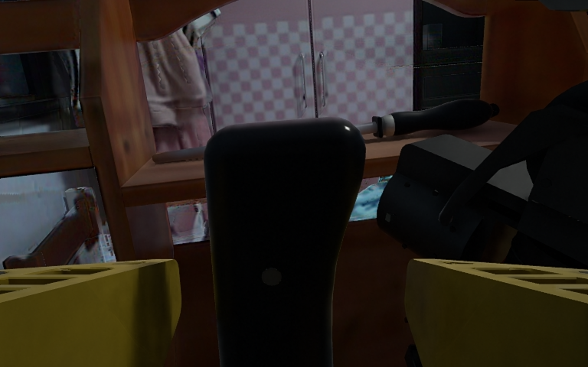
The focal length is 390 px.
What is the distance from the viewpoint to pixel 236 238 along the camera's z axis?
0.08 meters

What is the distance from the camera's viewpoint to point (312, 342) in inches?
3.35

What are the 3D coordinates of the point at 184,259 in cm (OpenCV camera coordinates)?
(-11.2, 7.8, 39.6)

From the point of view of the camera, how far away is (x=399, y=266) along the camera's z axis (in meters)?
0.41

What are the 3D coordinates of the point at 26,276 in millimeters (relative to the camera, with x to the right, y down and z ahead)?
(-42, 15, 61)

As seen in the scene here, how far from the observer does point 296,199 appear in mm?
76

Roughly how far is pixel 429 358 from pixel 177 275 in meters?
0.06

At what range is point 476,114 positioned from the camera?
1.130 ft

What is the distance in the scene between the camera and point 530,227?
0.15 m

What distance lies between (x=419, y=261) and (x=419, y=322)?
1.4 centimetres

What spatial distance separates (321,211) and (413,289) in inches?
1.30

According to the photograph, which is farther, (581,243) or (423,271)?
(581,243)

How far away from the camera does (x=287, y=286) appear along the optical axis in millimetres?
81

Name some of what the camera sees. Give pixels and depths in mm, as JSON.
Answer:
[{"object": "silver honing rod", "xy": [455, 121], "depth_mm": 345}, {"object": "black handled knife", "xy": [297, 197], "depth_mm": 76}]

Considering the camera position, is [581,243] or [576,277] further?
[581,243]

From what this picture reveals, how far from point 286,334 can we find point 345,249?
33.3cm

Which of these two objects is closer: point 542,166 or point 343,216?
point 343,216

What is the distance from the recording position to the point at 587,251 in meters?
0.14
